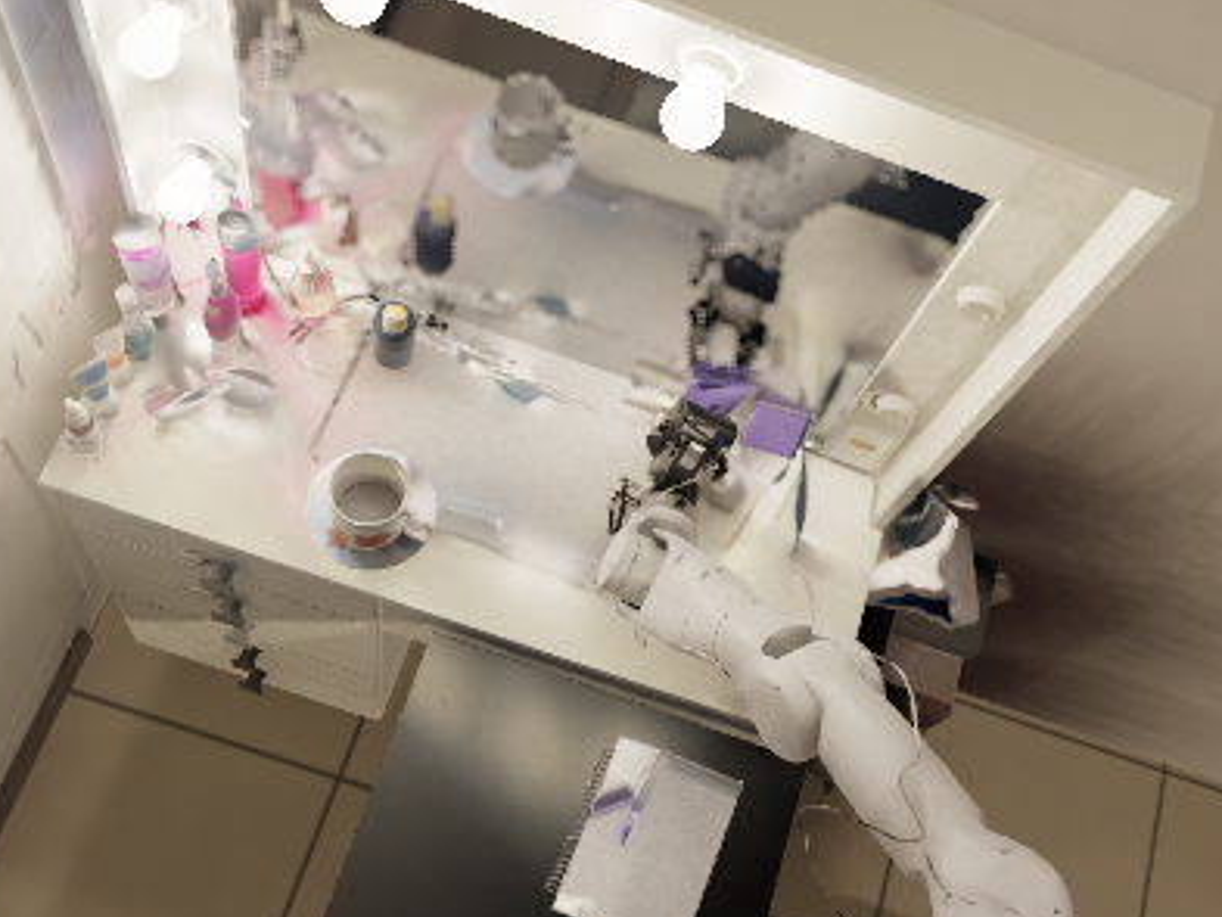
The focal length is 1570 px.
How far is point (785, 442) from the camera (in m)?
1.973
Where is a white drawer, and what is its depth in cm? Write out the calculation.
Location: (132, 589)
Endpoints: (106, 585), (379, 668)
Size in the image = sqrt((379 - 106)^2 + (668 - 585)^2) = 285 px
Actual size ≈ 39.7 cm
Depth = focal length * actual size / size in the image = 1570 * 39.7 / 285 = 218.7 cm
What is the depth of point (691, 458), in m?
1.887
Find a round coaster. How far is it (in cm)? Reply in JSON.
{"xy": [405, 551], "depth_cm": 183.9}
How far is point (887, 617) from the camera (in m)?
2.132
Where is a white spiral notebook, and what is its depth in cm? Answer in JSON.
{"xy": [657, 794], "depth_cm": 179.6}
